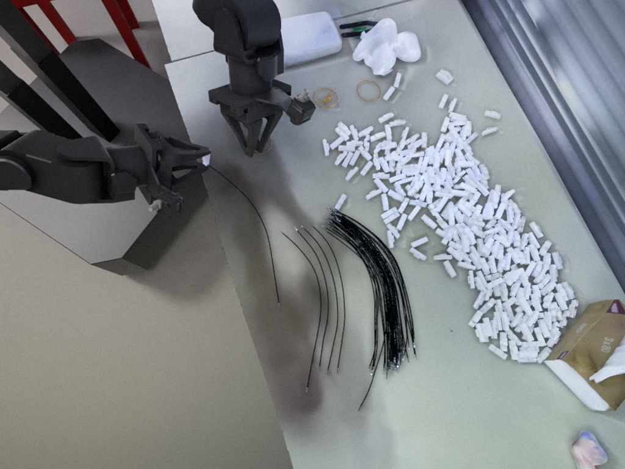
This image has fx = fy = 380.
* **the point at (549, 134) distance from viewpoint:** 77.8cm
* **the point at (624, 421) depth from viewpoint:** 58.1cm
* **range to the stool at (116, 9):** 120.4cm
